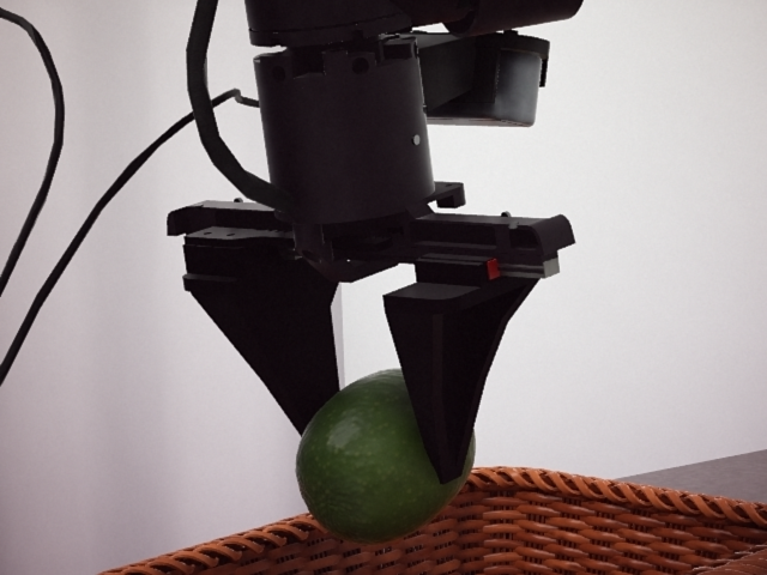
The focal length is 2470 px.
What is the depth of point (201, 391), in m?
2.141
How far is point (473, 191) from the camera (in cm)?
201.9
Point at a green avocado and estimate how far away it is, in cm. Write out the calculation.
Location: (375, 433)
Edge pixels: (317, 411), (440, 512)
Span in the image = sqrt((440 - 317)^2 + (512 - 411)^2) = 159 px
Physical span ≈ 5.6 cm
Distance = focal length * physical span / span in the image = 2470 * 5.6 / 159 = 87.0 cm
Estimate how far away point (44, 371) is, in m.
2.051
